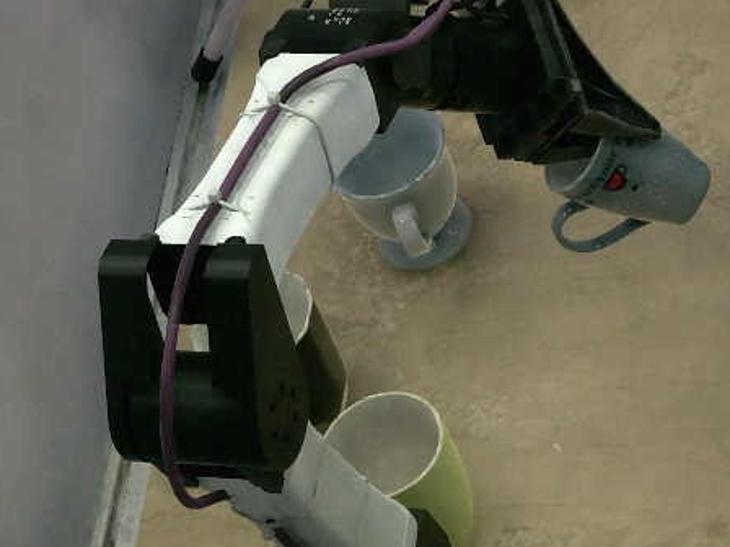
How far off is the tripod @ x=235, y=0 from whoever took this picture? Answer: 2.64m
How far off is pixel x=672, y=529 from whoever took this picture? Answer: 2.31m
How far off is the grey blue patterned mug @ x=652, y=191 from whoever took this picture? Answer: 2.29m
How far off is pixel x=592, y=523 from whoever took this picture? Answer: 2.34m
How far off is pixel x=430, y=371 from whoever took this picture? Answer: 2.45m
